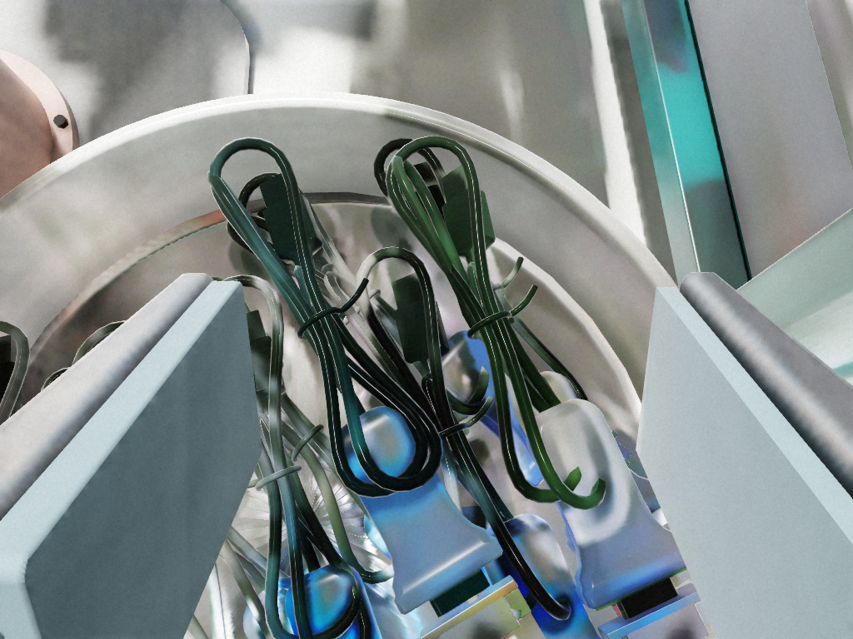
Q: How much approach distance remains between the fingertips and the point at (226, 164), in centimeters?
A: About 20.8 centimeters.
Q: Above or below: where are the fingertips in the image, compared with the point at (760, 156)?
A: Below.
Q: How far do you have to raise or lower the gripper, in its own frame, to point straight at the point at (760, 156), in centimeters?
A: 2.7 centimeters down.
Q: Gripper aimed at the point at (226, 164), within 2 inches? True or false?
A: False.
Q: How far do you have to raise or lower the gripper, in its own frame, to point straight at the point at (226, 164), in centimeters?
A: 1.8 centimeters down.
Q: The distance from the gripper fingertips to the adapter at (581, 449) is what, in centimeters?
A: About 13.9 centimeters.
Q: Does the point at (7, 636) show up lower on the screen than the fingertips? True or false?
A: True.
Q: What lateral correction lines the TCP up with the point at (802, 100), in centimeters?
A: 15.0 centimeters to the right.
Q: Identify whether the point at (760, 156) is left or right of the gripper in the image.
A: Right.
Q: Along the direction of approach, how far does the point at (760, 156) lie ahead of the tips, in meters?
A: About 0.279 meters.
